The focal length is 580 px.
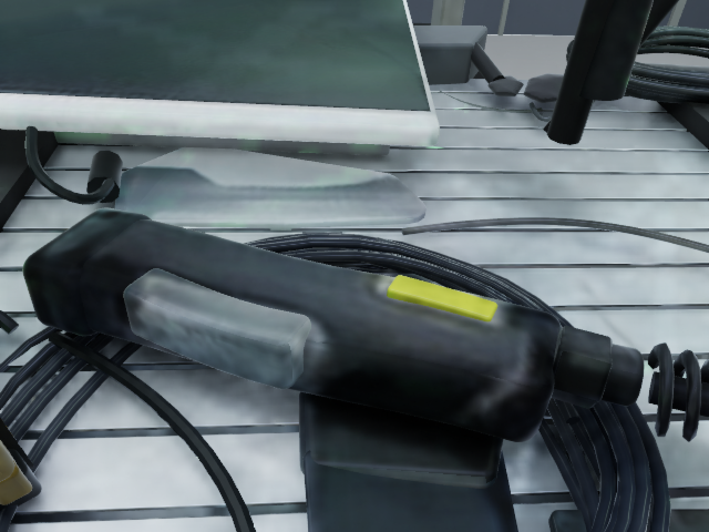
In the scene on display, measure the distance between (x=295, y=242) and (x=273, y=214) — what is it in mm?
36

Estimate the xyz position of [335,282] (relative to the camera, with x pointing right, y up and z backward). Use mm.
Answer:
(-7, -6, -204)

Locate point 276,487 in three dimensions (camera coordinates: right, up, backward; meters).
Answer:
(-0.026, -0.072, -0.189)

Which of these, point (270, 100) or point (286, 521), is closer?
point (286, 521)

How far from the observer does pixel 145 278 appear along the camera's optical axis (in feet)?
0.656

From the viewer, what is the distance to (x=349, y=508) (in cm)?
17.4

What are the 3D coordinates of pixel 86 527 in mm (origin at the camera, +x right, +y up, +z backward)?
(-82, -79, -176)

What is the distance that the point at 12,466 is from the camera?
0.159m

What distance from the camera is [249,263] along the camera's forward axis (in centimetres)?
21.2

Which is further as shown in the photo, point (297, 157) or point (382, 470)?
point (297, 157)

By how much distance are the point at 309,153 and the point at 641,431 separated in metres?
0.242

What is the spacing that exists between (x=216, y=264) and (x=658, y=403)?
151mm

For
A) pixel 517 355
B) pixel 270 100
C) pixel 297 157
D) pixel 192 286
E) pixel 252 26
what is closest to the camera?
pixel 517 355

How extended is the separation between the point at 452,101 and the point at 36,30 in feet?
0.932

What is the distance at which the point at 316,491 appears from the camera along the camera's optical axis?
0.177m

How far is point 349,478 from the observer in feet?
0.595

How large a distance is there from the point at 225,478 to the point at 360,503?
42 mm

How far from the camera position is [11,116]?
0.286 m

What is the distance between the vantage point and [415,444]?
0.190 metres

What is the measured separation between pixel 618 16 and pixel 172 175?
0.772ft

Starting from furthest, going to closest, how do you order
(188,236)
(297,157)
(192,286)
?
(297,157)
(188,236)
(192,286)

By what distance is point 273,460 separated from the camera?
0.196 m
